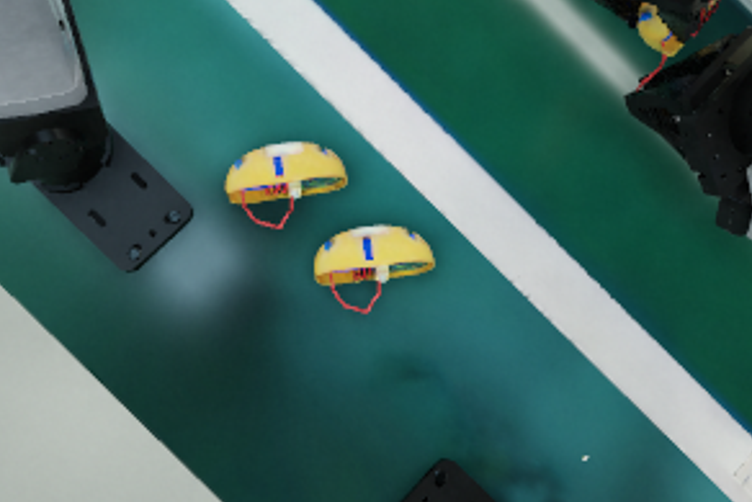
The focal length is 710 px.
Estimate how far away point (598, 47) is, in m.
0.603
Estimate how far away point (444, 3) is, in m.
0.590
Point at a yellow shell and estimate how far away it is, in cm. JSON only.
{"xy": [338, 253], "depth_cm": 52.0}
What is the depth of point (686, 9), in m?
0.392
